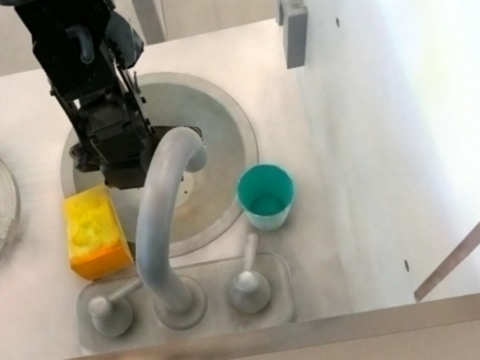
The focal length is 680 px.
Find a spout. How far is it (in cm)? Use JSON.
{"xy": [169, 286], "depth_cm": 40.4}
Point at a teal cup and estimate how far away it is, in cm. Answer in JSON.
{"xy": [265, 181], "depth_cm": 50.8}
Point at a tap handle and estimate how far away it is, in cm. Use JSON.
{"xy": [106, 308], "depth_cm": 45.3}
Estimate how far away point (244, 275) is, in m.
0.447
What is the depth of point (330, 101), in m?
0.412
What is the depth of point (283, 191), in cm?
50.7
